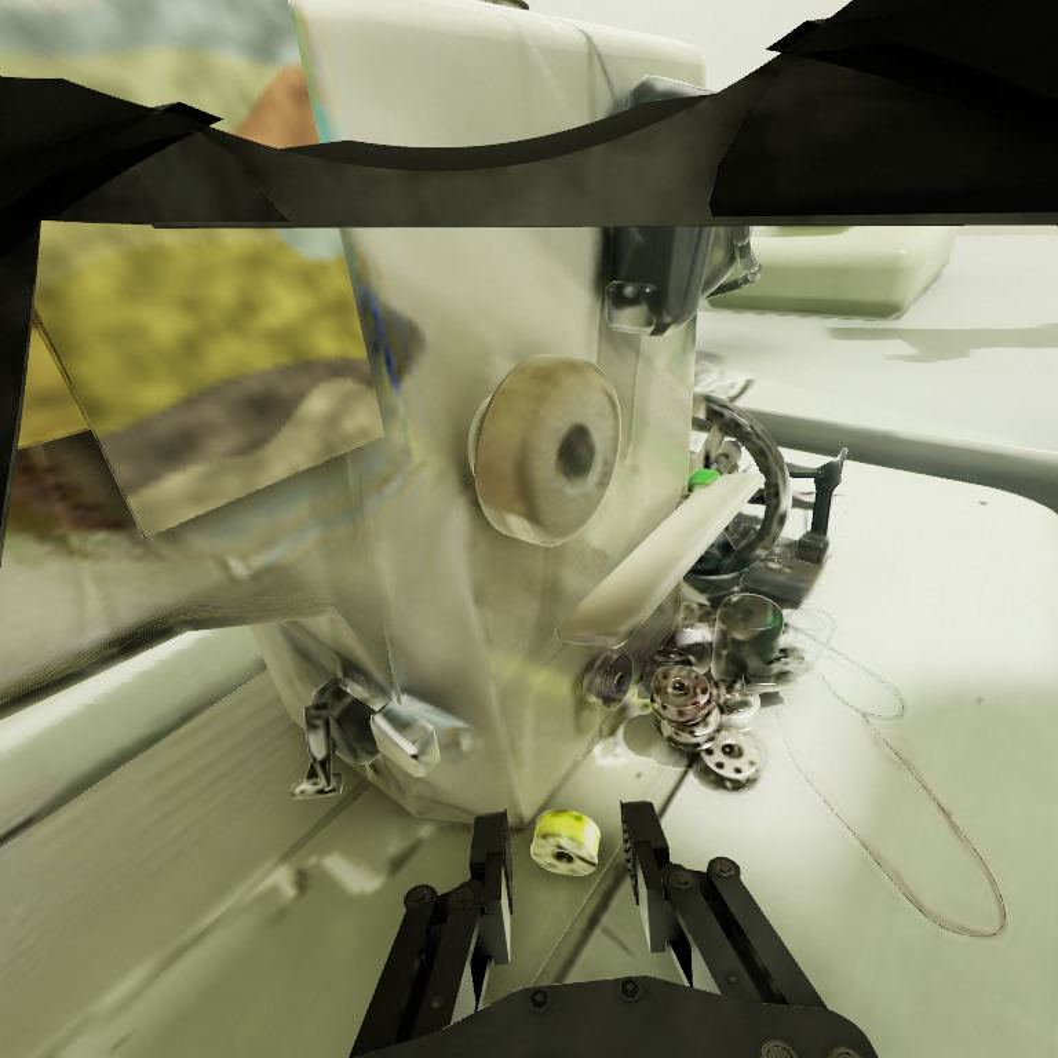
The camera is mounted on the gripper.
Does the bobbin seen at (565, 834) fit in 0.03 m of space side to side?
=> yes
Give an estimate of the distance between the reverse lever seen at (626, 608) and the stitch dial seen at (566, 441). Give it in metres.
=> around 0.057 m
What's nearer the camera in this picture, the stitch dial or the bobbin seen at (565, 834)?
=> the stitch dial
